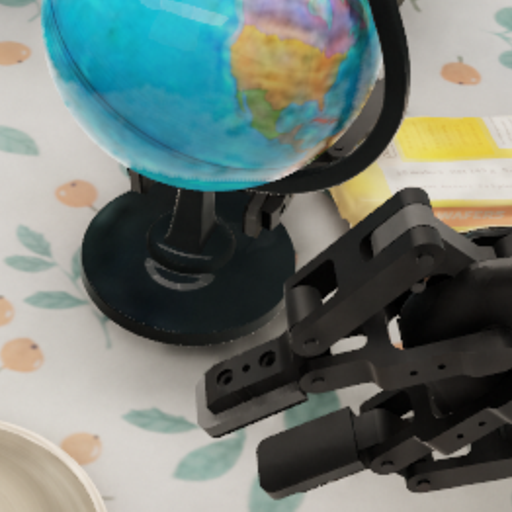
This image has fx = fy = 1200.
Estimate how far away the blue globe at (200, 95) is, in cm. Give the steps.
True span ≈ 13.1 cm
Edges: (72, 116), (410, 61)
Span in the image = √((410 - 72)² + (116 - 61)²) = 342 px
Depth = focal length · true span / span in the image = 1200 · 13.1 / 342 = 46.0 cm
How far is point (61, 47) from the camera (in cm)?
45.2
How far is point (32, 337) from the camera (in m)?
0.54
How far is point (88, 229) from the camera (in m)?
0.58
